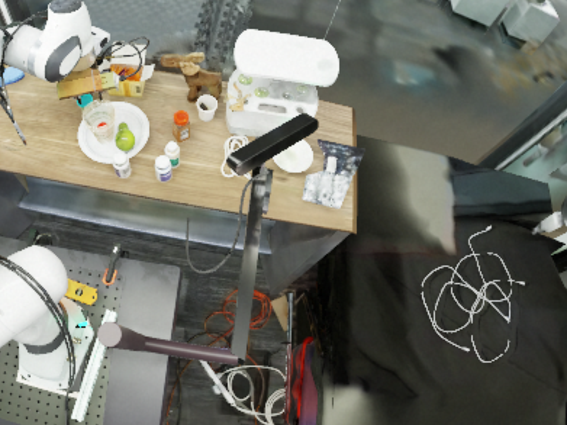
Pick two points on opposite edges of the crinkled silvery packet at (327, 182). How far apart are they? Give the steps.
Actual size ≈ 12.2 cm
Opposite edges: (309, 175), (346, 190)
Size in the image = √((346 - 309)² + (190 - 175)²) = 40 px
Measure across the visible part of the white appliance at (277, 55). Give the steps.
Actual size ≈ 26.9 cm
Opposite edges: (236, 42), (337, 74)
Size in the image = √((337 - 236)² + (74 - 42)²) = 106 px
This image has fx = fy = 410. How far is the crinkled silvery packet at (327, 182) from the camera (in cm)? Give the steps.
Distance from the camera = focal length × actual size / size in the image = 410 × 12.2 / 40 = 125.0 cm
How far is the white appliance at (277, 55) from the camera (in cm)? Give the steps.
Distance from the camera = focal length × actual size / size in the image = 410 × 26.9 / 106 = 104.0 cm
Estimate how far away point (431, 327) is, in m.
1.249
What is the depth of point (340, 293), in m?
1.295
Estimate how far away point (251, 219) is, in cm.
68.1
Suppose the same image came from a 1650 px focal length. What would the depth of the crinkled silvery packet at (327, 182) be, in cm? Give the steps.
Distance from the camera = focal length × actual size / size in the image = 1650 × 12.2 / 40 = 503.2 cm
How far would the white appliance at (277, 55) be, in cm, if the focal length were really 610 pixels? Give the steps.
Distance from the camera = focal length × actual size / size in the image = 610 × 26.9 / 106 = 154.8 cm
